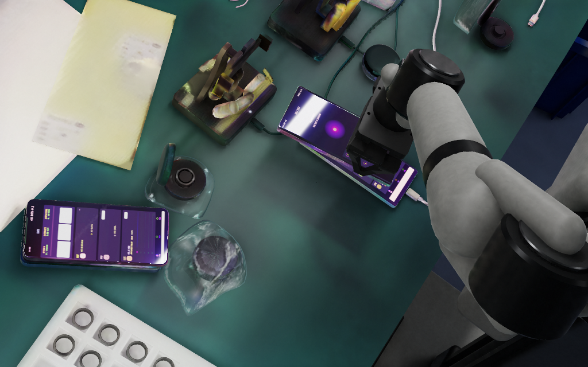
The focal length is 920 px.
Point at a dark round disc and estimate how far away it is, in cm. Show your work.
Position in the image: (171, 170)
Opposite edges: (160, 158), (200, 193)
Apparent span = √((200 - 160)² + (193 - 158)²) = 53 px
True span ≈ 6.9 cm
Distance from the camera = focal length × true span / apparent span = 920 × 6.9 / 53 = 119.8 cm
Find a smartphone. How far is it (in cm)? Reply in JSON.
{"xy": [324, 121], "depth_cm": 118.5}
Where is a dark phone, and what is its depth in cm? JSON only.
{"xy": [31, 264], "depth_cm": 107.5}
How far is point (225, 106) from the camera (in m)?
1.17
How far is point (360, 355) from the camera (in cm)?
114.7
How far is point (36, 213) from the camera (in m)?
1.08
